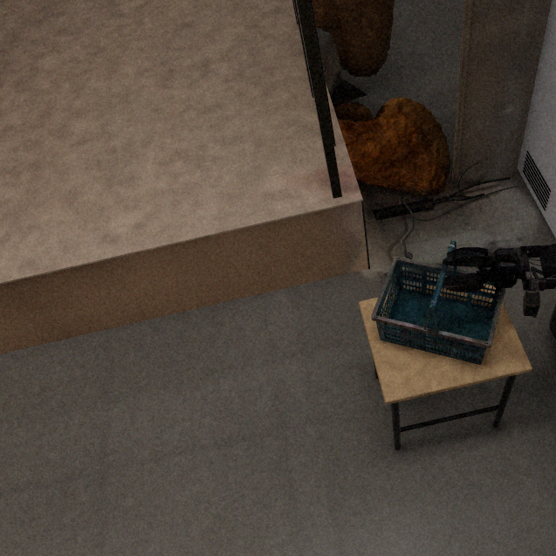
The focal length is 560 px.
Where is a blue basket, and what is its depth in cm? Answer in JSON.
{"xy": [415, 314], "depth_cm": 150.9}
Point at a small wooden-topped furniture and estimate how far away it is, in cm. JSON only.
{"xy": [417, 372], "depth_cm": 142.0}
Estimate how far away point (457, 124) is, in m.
2.026
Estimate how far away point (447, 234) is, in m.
2.191
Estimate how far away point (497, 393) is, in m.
1.816
